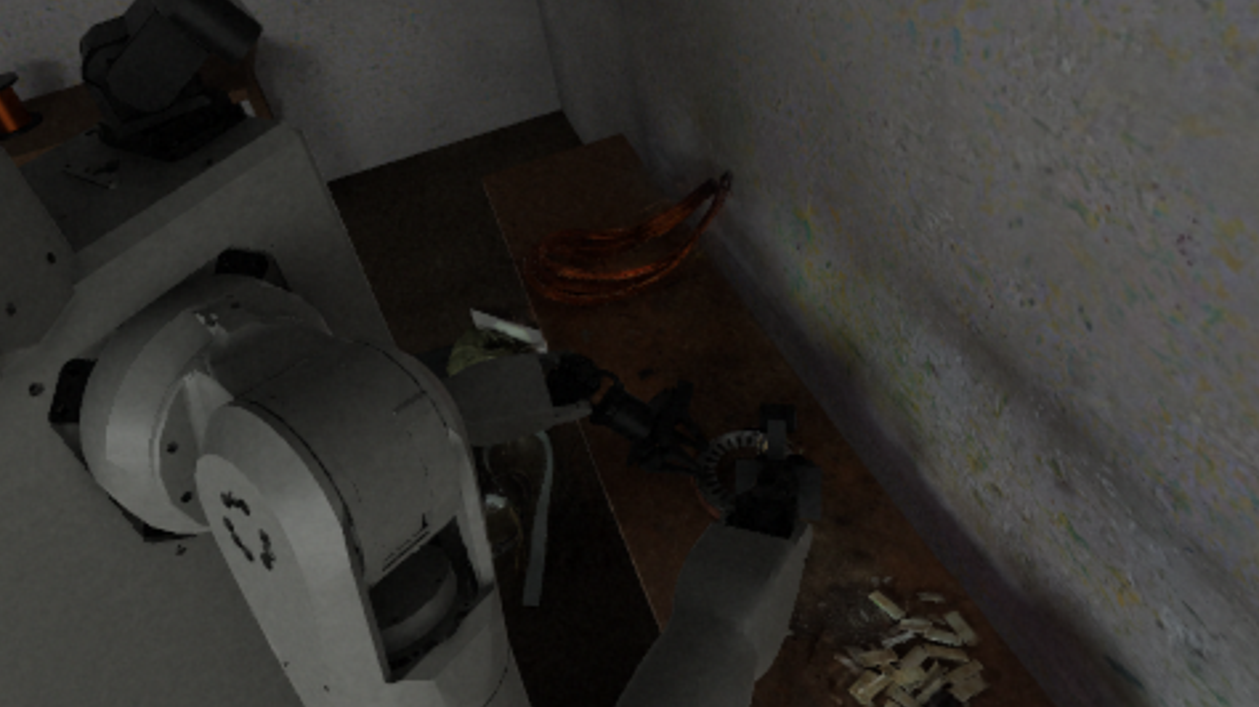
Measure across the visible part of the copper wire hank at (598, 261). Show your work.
True size ≈ 35.7 cm
Edges: (531, 286), (711, 222)
Size in the image = √((711 - 531)² + (286 - 222)²) = 191 px
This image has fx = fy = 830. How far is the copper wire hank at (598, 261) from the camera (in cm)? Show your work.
Depth = focal length × true size / size in the image = 830 × 35.7 / 191 = 155.1 cm
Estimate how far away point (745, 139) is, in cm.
141.8
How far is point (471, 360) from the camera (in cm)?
219.2
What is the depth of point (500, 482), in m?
1.901
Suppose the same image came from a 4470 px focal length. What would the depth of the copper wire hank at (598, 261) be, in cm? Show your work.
Depth = focal length × true size / size in the image = 4470 × 35.7 / 191 = 835.5 cm
